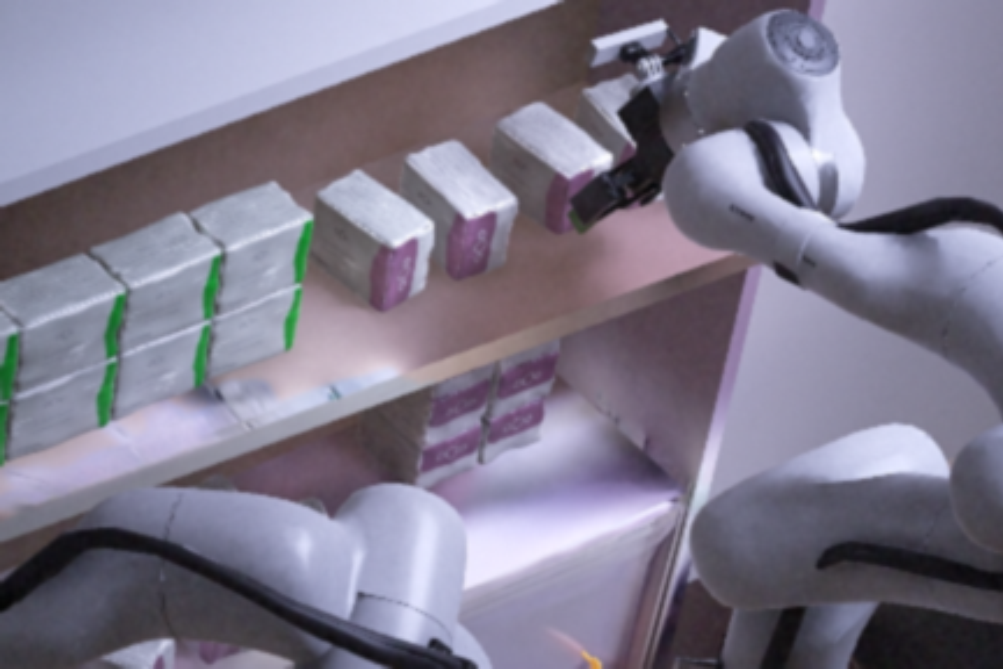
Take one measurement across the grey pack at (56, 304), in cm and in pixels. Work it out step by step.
Physical span ≈ 9.1 cm
Endpoints: (43, 267), (79, 369)
Apparent span = √((79 − 43)² + (369 − 267)²) = 108 px
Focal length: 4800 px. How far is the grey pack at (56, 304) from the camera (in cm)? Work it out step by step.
Depth = focal length × physical span ÷ apparent span = 4800 × 9.1 ÷ 108 = 404.4 cm
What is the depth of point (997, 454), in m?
3.793
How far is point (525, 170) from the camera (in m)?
4.348
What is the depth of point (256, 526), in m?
3.412
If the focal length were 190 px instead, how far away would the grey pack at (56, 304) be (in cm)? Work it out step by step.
Depth = focal length × physical span ÷ apparent span = 190 × 9.1 ÷ 108 = 16.0 cm
